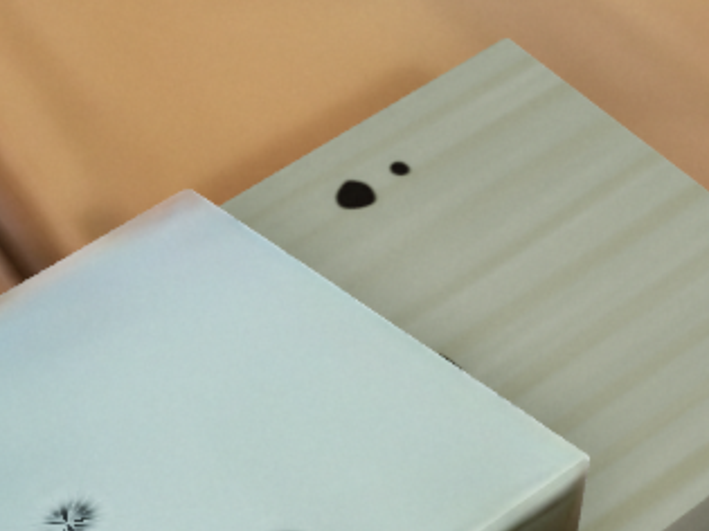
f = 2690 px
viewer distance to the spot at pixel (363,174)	0.27 m.
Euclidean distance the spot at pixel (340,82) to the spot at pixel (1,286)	0.05 m.
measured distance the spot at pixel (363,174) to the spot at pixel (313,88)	0.03 m.
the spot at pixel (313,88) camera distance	0.30 m.
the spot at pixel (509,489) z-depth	0.23 m.
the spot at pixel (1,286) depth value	0.28 m.
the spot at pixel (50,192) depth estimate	0.29 m.
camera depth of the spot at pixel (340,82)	0.30 m.
